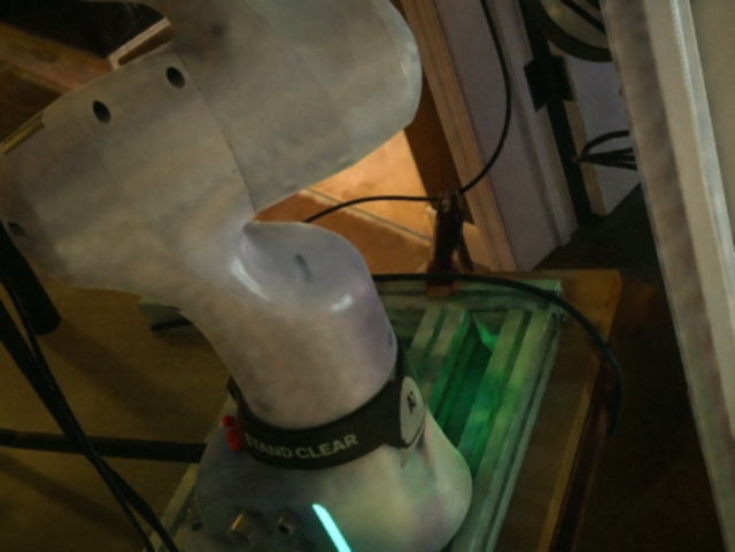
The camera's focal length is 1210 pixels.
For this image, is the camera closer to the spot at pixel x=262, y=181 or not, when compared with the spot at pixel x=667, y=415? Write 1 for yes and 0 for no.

1

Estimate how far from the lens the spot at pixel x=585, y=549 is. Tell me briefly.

Roughly 5.8 ft from the viewpoint.

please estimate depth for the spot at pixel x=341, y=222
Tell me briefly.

Somewhere near 8.6 ft.

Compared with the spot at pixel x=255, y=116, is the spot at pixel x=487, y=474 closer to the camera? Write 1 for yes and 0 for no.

0

